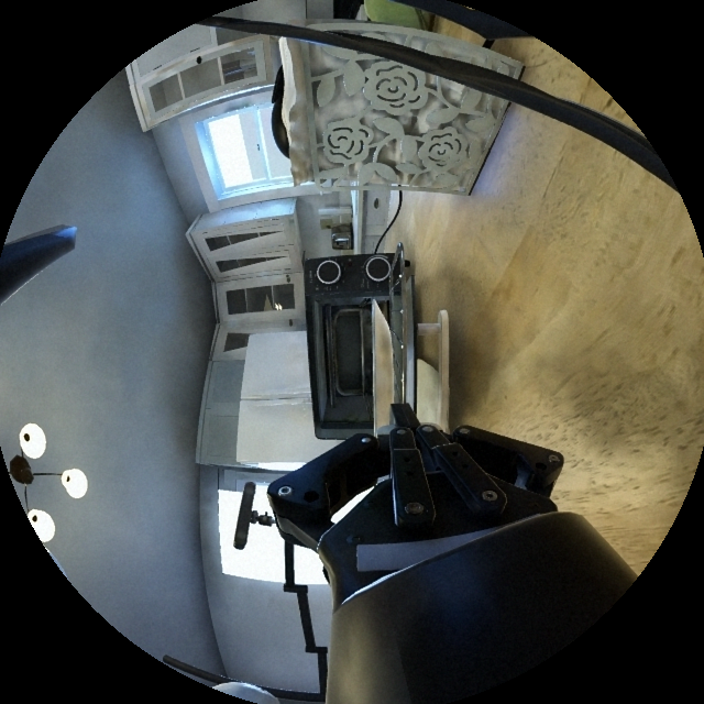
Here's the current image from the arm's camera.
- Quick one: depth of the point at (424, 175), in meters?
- 0.188 meters.
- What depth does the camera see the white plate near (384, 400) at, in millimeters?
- 208 millimeters.
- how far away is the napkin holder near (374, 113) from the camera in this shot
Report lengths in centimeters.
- 12.6 centimeters.
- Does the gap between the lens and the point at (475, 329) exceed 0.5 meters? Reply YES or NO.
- NO.
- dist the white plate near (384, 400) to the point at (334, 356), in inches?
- 18.1 inches.
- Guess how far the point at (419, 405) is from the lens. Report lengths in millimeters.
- 395 millimeters.
